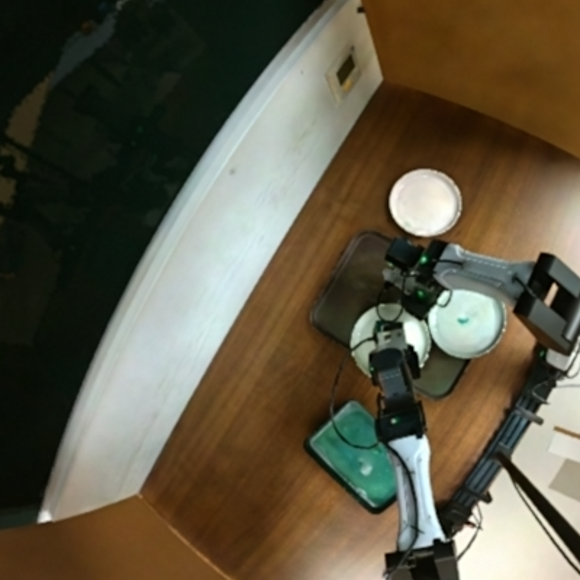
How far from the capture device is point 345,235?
908 mm

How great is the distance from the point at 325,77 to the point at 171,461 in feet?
3.825

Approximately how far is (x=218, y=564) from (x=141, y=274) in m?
0.918

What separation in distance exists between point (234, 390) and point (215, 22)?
0.871 meters

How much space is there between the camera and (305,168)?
2.885 ft

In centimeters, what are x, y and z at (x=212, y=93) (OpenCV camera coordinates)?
(-14.5, -35.4, 56.1)

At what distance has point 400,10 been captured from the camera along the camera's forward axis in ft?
2.031

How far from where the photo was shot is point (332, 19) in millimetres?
625

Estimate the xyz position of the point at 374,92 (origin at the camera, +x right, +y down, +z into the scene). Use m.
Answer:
(0.262, -0.616, 0.955)

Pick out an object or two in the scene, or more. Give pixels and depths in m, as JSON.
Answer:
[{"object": "white plate", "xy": [415, 212], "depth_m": 0.847}]

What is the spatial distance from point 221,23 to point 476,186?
2.357 ft

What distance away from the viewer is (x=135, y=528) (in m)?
0.851

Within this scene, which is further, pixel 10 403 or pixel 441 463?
pixel 441 463

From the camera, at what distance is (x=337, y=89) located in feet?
2.518

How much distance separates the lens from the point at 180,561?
0.818 meters

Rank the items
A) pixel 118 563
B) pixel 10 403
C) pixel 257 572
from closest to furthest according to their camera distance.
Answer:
pixel 10 403
pixel 118 563
pixel 257 572

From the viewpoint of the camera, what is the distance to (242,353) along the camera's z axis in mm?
953

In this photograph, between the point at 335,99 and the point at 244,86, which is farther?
the point at 335,99
